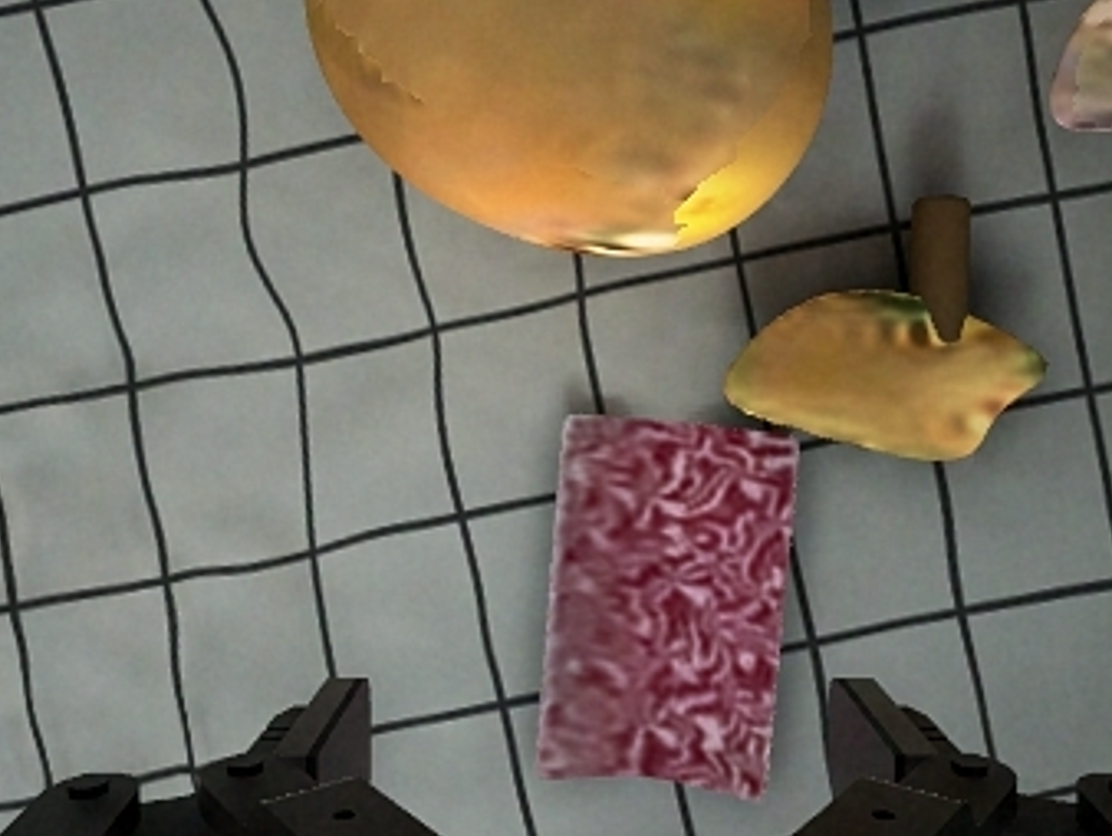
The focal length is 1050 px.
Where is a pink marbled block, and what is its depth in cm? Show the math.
Location: (695, 715)
Endpoints: (648, 776), (682, 421)
Size in pixels = √((682 - 648)² + (776 - 421)²) = 357 px
True size ≈ 8.6 cm
Distance = focal length × true size / size in pixels = 1050 × 8.6 / 357 = 25.3 cm
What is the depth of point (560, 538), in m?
0.248
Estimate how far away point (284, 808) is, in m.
0.118
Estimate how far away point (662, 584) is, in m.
0.253
